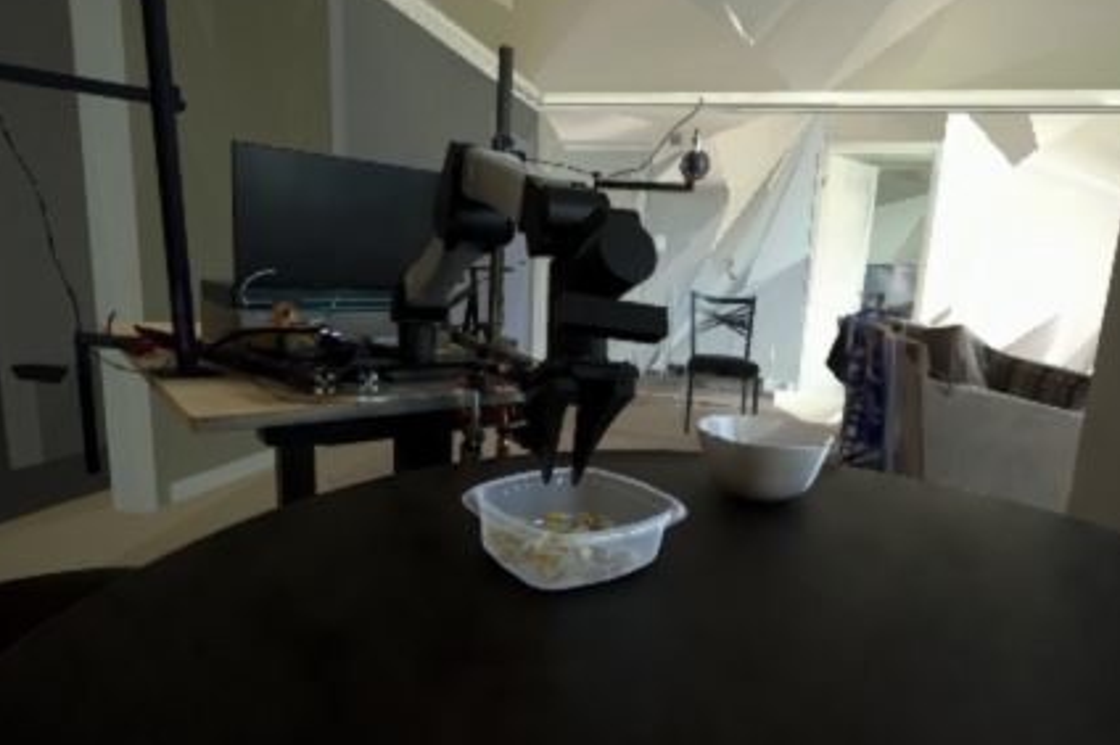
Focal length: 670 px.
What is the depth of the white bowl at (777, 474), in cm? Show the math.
True span ≈ 13.9 cm
Edge pixels: (703, 457), (826, 457)
Span in pixels = 826 - 703 = 123 px
Distance = focal length · true span / span in pixels = 670 · 13.9 / 123 = 75.7 cm
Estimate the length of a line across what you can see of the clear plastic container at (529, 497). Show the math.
True span ≈ 17.9 cm
Edge pixels: (483, 542), (680, 503)
Span in pixels = √((680 - 483)² + (542 - 503)²) = 201 px
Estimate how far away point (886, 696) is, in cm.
43.4
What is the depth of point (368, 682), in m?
0.42
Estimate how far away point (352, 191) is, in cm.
130.2
